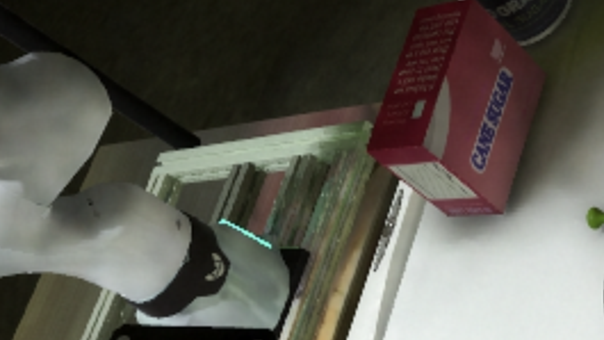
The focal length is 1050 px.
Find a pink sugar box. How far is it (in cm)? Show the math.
Pixel: (454, 87)
Opposite edges: (428, 200), (489, 16)
Size in the image = sqrt((489 - 428)**2 + (200 - 16)**2) = 194 px
Real size ~ 17.2 cm
Depth = focal length * real size / size in the image = 1050 * 17.2 / 194 = 93.1 cm
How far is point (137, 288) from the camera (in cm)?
110.4
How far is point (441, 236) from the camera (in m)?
0.980
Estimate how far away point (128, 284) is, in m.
1.095
